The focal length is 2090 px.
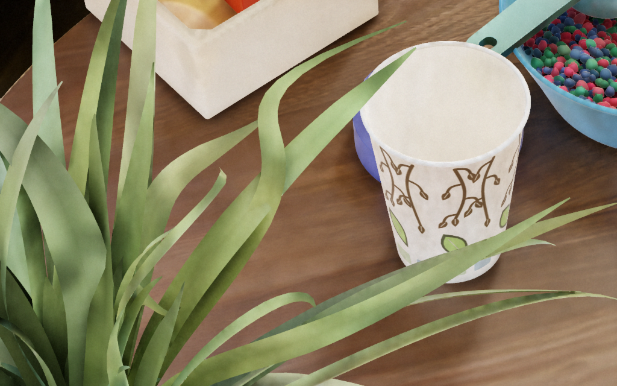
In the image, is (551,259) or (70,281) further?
(551,259)

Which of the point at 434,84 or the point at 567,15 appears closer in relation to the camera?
the point at 434,84

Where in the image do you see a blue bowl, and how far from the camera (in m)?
(568, 104), 1.142 m

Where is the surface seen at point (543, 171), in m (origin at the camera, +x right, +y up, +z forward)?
(0.133, 0.012, 1.183)

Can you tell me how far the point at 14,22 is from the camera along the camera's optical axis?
2823mm

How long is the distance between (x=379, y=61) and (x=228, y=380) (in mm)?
371

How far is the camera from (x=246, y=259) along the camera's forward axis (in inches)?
34.46

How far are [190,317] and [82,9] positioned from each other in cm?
197.7

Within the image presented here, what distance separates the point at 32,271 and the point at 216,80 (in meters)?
0.382

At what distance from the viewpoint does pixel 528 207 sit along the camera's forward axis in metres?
1.166

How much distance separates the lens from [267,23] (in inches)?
47.57

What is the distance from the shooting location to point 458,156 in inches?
45.20

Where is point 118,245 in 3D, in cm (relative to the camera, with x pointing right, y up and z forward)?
(-8.0, -2.2, 87.3)

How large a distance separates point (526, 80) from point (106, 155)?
15.97 inches

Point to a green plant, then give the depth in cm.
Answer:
(39, 312), 86.1 cm

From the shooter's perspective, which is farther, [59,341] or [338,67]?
[338,67]

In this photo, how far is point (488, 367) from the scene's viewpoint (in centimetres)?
109.7

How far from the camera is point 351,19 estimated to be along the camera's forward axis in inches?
49.53

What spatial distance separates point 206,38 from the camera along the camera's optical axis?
46.67 inches
